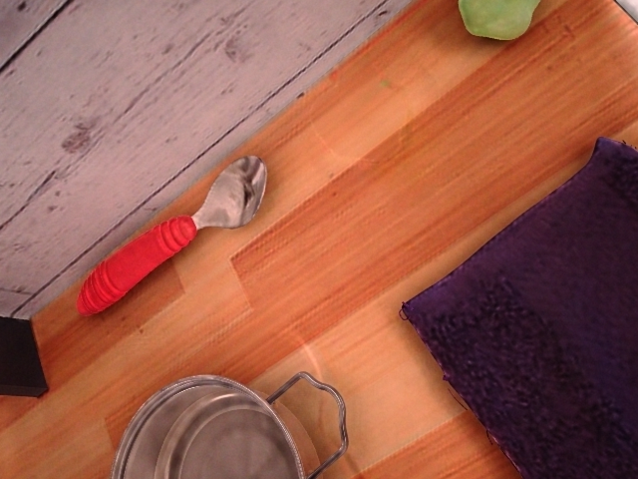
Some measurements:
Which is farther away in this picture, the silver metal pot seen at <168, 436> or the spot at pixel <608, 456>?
The silver metal pot seen at <168, 436>
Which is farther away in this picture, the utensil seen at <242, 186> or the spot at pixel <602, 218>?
The utensil seen at <242, 186>
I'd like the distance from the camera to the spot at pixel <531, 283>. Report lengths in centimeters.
Roughly 22.9 cm
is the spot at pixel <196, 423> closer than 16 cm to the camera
No
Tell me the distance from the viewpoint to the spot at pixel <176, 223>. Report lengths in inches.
Roughly 12.5 in
